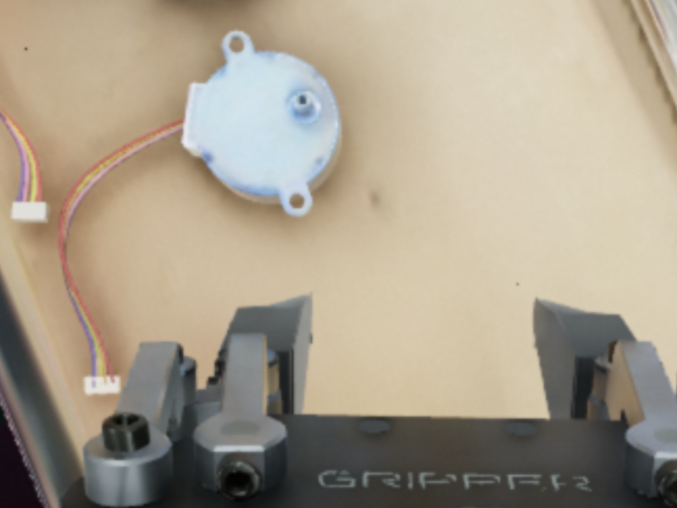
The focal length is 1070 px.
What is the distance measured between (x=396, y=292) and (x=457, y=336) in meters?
0.020

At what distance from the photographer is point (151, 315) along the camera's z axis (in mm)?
291

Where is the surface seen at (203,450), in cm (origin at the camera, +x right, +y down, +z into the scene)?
(-1.6, 2.3, 12.4)

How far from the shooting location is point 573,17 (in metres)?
0.294

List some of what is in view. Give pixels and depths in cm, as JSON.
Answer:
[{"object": "grey round wired module", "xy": [263, 125], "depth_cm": 27.7}]

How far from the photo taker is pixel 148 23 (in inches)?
11.75

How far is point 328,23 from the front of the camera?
0.973 ft

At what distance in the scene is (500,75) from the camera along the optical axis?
11.55 inches

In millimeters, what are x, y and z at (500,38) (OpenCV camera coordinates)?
(45, -59, 294)

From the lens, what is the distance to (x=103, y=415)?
28.9 centimetres

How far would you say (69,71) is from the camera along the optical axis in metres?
0.298

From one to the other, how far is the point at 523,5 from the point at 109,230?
5.05 inches

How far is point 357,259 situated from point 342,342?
0.075 ft

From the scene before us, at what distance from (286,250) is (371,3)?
0.072 meters

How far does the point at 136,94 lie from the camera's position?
0.297 metres
